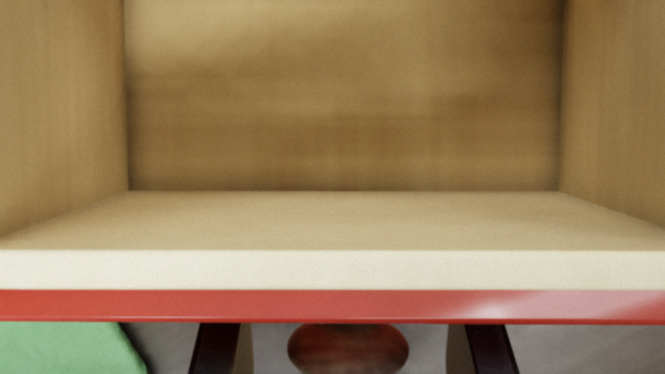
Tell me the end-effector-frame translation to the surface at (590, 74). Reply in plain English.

The gripper should go 5.0 centimetres right, 4.1 centimetres up and 3.1 centimetres forward.

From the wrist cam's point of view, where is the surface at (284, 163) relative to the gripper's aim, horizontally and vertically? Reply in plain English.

Roughly 1.5 centimetres left and 1.5 centimetres up.

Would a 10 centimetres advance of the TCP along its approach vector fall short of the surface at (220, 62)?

No

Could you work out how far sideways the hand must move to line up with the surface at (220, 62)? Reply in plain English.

My estimate is 3.0 centimetres left.

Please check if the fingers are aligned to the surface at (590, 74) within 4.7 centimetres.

No

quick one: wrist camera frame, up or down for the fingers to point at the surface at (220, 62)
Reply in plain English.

It's up.

